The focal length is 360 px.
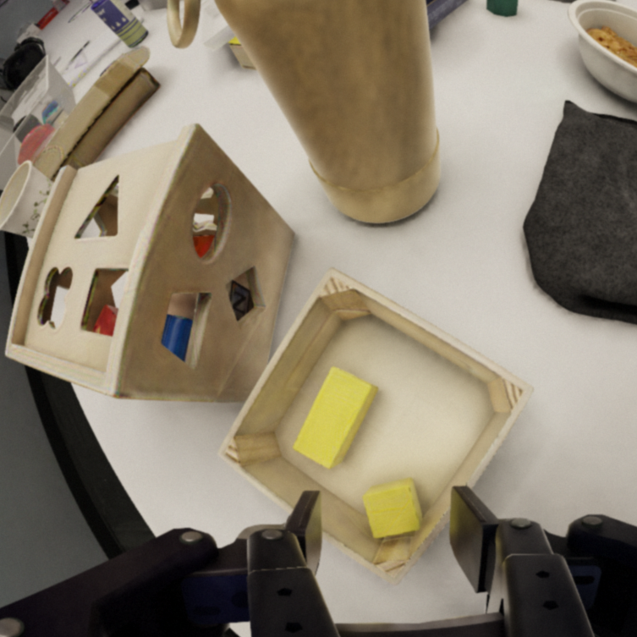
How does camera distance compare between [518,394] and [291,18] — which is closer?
[291,18]

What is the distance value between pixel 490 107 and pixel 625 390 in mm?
265

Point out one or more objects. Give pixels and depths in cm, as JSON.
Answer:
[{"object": "wooden shape sorter cube", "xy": [154, 239], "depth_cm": 15.4}, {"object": "yellow block", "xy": [337, 425], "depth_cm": 21.6}]

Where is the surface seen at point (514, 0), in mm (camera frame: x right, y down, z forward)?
(205, -384, 268)

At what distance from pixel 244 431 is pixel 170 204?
0.137 meters

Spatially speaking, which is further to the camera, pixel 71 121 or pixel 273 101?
pixel 71 121

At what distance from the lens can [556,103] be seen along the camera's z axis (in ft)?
0.823

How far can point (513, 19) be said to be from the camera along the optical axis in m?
0.290

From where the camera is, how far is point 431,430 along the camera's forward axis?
22.3cm

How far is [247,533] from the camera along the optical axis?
0.083m

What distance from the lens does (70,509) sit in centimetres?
111.5

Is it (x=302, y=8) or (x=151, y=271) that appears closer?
(x=302, y=8)

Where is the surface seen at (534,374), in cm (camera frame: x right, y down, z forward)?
(14.5, 3.5, 21.3)

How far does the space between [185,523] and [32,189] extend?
389 millimetres

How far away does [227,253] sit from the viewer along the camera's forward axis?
210 mm

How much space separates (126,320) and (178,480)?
0.197 m

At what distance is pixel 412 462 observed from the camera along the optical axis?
0.728ft

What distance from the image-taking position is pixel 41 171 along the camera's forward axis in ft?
1.248
